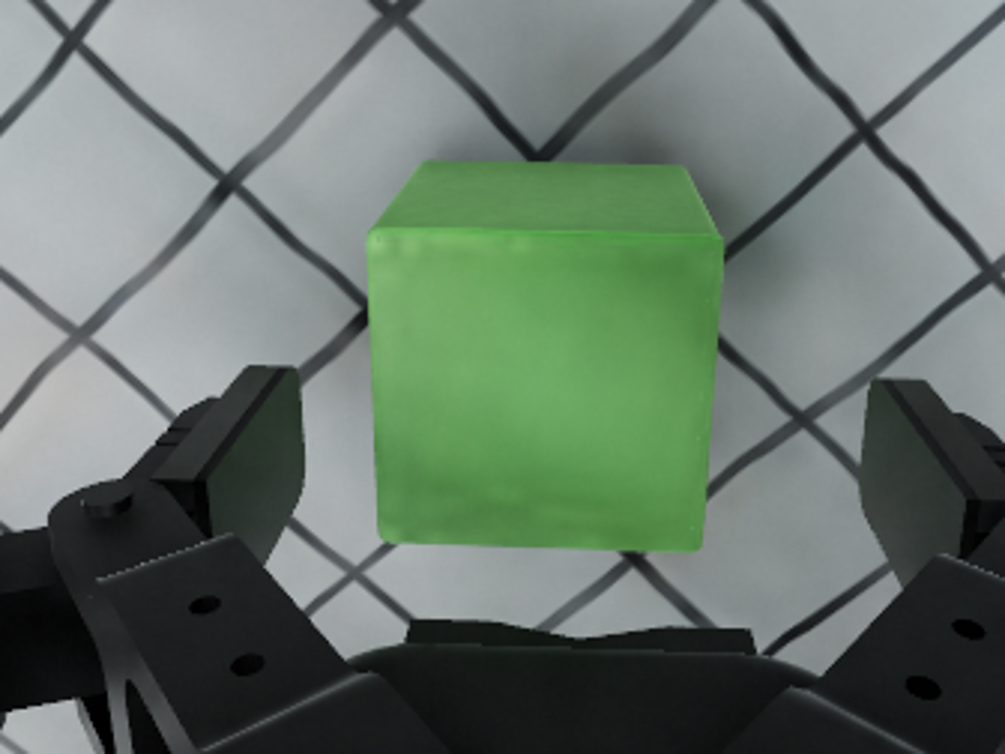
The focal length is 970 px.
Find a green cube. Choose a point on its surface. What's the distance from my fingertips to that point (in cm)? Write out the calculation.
Where the fingertips would meet: pixel (580, 413), depth ≈ 15.4 cm
Green cube: pixel (548, 357), depth ≈ 14.0 cm
Forward = object depth - fingertip depth = 14.0 - 15.4 = -1.4 cm
Right of the fingertips ≈ -0.5 cm
Down from the fingertips ≈ -1.0 cm
Straight-line distance = √(forward² + right² + down²) = √((-1.4)² + (-0.5)² + (-1.0)²) = 1.8 cm
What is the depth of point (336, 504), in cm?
20.8
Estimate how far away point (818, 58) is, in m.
0.177
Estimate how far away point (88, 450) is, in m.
0.206
